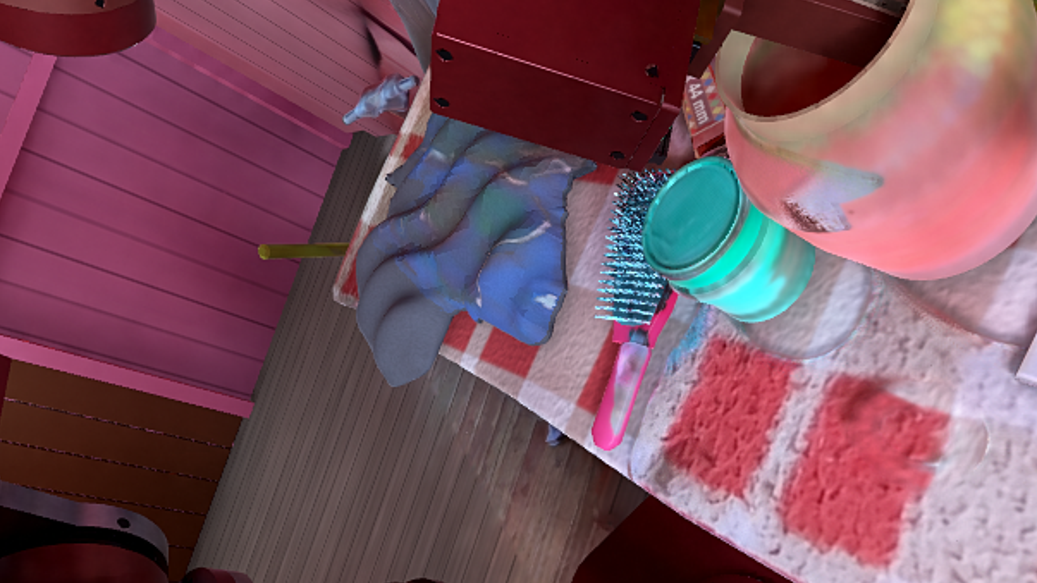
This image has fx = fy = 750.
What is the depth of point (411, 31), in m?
1.35
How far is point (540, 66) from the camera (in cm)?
21.2
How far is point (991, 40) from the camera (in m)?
0.24
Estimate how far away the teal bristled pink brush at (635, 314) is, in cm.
44.4
